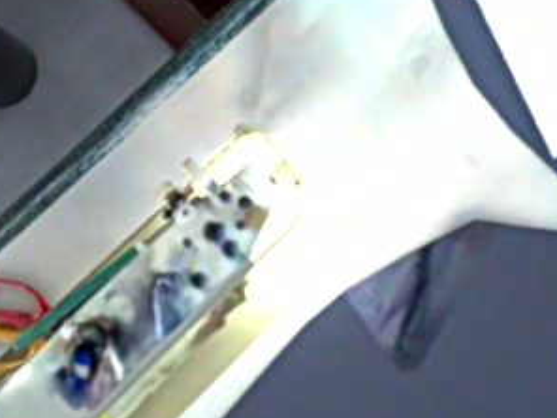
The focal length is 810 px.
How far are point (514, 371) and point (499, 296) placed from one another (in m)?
0.085

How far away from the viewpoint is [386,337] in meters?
0.911

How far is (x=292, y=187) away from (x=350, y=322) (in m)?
0.167

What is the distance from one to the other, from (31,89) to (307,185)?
69.0 cm

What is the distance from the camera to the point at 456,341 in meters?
0.906

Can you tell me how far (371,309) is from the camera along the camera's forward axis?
35.95 inches

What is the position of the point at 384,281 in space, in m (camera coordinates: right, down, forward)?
(0.121, 0.082, 0.914)

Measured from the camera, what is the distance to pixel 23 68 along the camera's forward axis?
1.364m

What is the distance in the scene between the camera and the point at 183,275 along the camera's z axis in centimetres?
70.7

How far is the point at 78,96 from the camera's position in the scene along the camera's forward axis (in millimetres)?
1423

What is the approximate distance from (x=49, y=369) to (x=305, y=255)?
32.2cm

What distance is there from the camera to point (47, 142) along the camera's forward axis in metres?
1.422

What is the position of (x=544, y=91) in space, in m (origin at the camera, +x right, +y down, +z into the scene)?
(0.296, -0.130, 0.870)

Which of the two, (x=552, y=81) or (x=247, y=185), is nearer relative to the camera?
(x=247, y=185)

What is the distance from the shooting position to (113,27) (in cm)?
142.7

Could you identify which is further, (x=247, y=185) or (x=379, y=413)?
(x=379, y=413)
